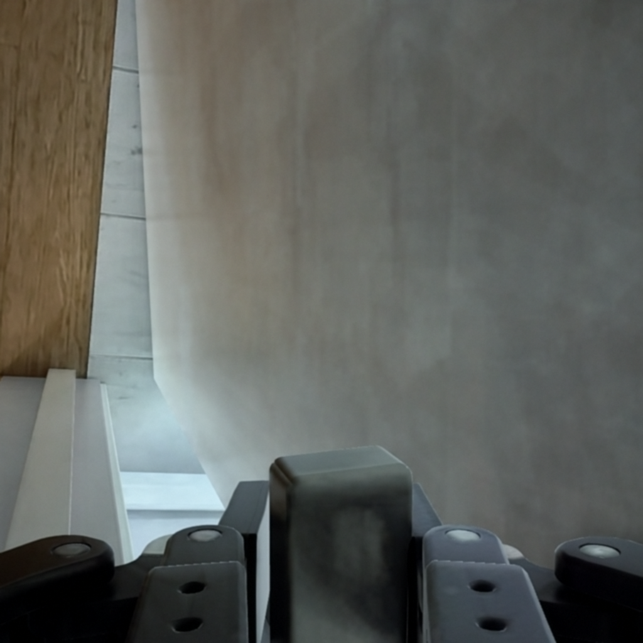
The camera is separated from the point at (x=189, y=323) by 65.0 centimetres.
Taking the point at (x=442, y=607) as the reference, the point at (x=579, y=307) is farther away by 6.6 centimetres.
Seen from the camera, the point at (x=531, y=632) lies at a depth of 6.8 centimetres.
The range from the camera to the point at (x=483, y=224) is 17.1 centimetres.
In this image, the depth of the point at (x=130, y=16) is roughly 98.2 centimetres.
